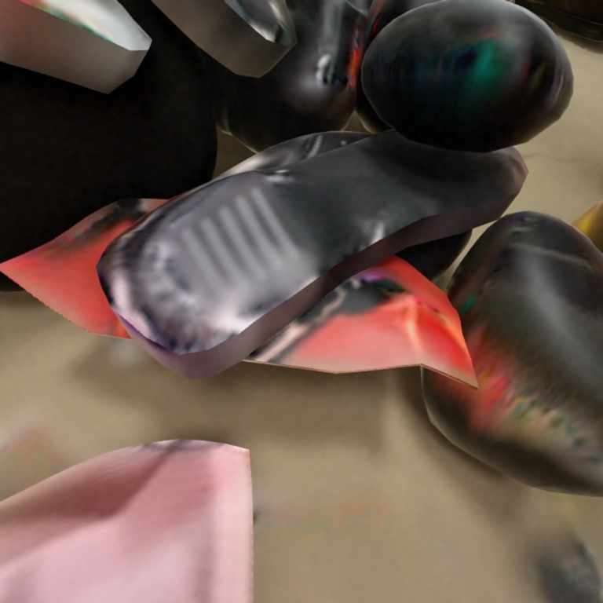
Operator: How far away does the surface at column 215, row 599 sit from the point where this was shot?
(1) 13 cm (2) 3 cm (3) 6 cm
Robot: 3
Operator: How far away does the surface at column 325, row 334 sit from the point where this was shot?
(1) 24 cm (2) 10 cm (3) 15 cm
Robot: 2
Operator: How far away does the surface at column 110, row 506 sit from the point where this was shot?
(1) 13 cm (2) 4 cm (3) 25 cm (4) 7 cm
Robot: 4
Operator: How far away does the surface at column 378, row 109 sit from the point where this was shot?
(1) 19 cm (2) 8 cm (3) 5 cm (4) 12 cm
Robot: 4
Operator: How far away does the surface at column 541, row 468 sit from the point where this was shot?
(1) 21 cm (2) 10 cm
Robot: 2
